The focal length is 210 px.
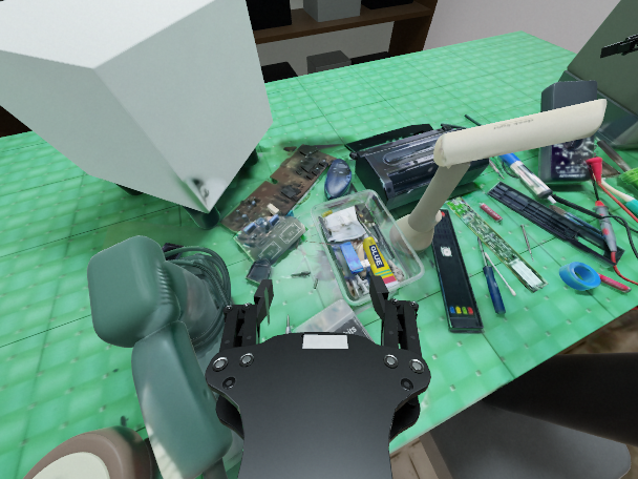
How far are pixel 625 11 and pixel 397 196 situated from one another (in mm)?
633

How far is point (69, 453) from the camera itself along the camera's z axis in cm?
22.7

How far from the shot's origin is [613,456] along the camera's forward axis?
0.540 meters

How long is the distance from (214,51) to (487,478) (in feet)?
3.457

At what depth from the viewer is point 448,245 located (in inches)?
13.89

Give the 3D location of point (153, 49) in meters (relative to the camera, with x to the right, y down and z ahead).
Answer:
(-0.159, -0.186, 0.211)

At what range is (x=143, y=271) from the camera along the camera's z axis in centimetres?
20.3

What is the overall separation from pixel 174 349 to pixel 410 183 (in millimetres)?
413

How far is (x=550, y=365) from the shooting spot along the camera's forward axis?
41.5 centimetres

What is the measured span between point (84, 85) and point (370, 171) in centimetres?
35.1

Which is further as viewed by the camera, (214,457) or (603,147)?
(603,147)

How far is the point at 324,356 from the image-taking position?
91mm

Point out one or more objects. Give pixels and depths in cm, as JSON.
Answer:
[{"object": "green remote circuit board", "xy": [505, 250], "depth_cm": 34.4}, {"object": "beige desk lamp", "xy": [562, 121], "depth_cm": 15.7}, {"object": "black remote back case", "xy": [569, 236], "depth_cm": 35.0}, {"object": "brown circuit board", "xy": [303, 175], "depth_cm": 43.8}, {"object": "blue tape roll", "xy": [589, 275], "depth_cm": 30.8}]

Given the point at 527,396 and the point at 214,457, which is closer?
the point at 214,457

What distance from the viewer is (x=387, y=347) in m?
0.095

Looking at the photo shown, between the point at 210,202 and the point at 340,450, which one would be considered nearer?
the point at 340,450

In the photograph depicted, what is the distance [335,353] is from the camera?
0.304 ft

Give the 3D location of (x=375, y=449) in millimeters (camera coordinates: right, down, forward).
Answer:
(17, 62, 64)
